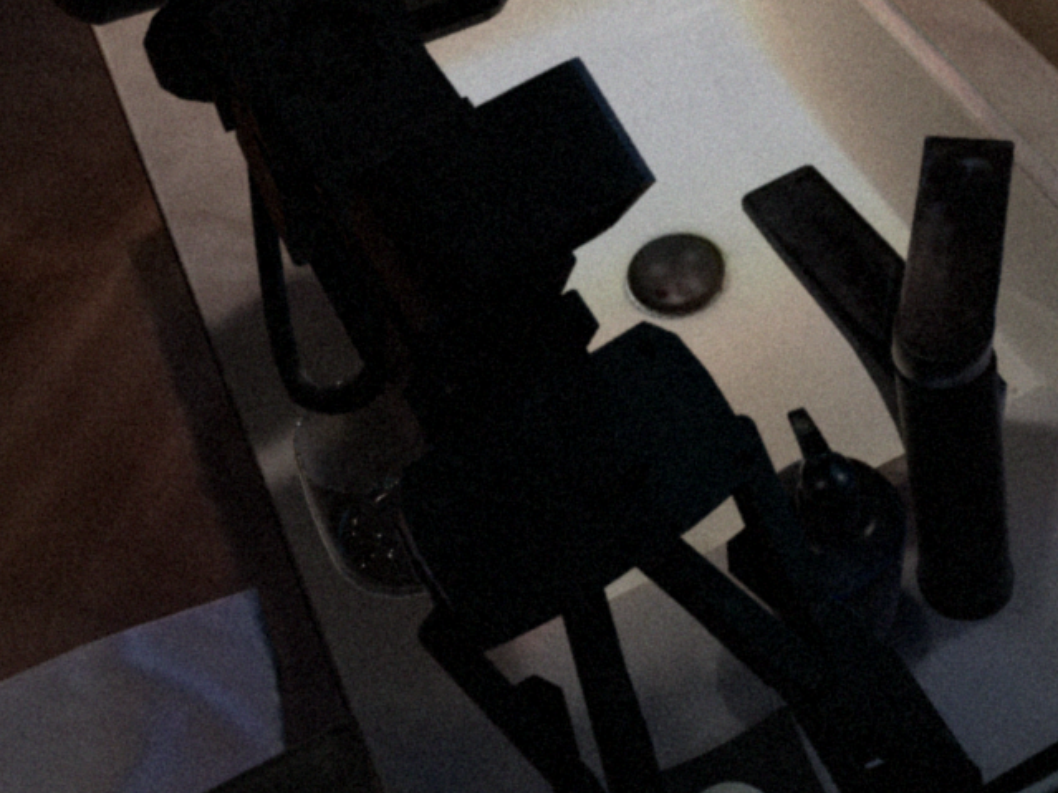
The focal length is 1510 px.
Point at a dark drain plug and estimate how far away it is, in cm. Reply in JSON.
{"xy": [671, 275], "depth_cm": 102.0}
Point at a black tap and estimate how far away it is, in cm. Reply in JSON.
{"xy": [870, 278], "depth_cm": 68.7}
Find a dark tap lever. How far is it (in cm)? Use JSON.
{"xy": [939, 267], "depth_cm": 63.5}
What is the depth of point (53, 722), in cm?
156.4
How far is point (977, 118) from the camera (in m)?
0.973
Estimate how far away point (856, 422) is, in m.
0.914
